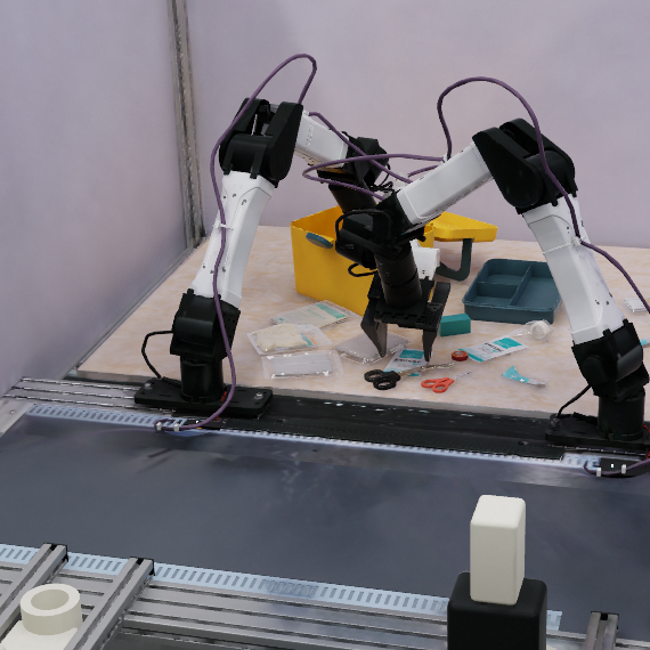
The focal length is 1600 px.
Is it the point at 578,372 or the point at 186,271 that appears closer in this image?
the point at 578,372

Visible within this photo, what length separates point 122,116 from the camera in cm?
280.8

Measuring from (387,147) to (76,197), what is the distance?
2.109 ft

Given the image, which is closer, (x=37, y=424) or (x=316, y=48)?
(x=37, y=424)

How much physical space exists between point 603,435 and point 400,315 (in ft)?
1.30

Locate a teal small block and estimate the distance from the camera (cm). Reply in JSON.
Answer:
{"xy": [448, 328], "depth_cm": 258.5}

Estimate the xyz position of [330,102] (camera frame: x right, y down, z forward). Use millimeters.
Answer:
(10, -417, 2994)

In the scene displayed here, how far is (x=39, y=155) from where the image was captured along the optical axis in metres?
2.51

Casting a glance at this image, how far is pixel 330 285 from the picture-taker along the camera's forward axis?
8.881ft

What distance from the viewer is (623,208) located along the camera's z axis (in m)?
2.91

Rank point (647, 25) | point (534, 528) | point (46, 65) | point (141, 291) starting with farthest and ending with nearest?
point (141, 291), point (647, 25), point (46, 65), point (534, 528)

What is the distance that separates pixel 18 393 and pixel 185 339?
0.29 m

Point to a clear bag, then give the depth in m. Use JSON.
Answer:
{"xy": [279, 338], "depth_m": 2.570}

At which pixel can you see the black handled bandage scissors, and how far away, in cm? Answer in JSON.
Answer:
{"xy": [387, 378], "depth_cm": 243.3}

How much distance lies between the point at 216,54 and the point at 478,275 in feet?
2.27

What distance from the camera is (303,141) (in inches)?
96.68

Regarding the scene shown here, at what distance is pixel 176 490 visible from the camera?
2133 millimetres

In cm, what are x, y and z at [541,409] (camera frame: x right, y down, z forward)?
(31.5, 12.4, 233.2)

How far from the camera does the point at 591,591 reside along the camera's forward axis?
1.87 meters

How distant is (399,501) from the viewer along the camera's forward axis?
208.7cm
